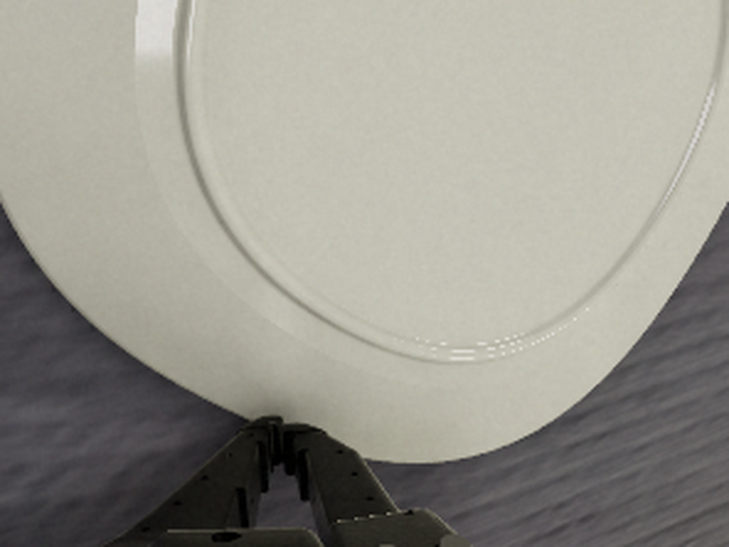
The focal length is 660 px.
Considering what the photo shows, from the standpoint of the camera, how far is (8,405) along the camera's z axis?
0.15m

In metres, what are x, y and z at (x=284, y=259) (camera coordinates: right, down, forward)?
(-0.017, -0.003, 0.140)

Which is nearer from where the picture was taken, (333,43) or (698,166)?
(333,43)

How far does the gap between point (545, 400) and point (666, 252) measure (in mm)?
53

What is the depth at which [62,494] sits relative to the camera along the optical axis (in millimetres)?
156

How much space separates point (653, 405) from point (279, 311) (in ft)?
0.47

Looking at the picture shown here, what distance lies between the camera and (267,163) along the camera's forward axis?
13.3cm

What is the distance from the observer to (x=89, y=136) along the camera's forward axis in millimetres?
126

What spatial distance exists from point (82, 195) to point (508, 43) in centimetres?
9.3

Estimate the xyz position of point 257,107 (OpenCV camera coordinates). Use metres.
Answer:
(-0.021, -0.032, 0.129)

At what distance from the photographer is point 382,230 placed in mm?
147

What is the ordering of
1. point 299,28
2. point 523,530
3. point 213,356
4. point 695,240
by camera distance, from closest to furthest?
point 299,28
point 213,356
point 695,240
point 523,530

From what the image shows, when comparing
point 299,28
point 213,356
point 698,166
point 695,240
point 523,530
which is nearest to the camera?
point 299,28

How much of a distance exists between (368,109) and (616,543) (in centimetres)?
19.1

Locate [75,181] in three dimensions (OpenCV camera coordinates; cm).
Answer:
(-5.7, -1.8, 12.9)

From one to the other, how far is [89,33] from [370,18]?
52mm

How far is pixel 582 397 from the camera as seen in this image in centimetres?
21.0

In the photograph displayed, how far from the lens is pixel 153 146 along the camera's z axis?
126 mm

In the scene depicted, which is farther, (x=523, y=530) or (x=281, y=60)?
(x=523, y=530)

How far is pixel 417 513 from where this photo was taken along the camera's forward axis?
103mm

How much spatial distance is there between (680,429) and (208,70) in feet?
0.66

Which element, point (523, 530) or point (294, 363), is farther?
point (523, 530)

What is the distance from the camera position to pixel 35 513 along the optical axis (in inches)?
6.12
